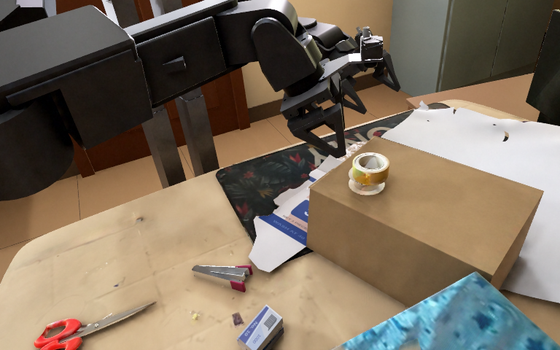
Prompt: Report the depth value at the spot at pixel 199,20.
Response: ~43.4 cm

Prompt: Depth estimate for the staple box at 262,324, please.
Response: ~53.3 cm

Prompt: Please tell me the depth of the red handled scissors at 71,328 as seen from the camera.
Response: ~58.9 cm

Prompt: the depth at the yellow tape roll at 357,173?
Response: ~56.6 cm

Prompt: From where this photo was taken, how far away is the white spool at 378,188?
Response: ~58.8 cm

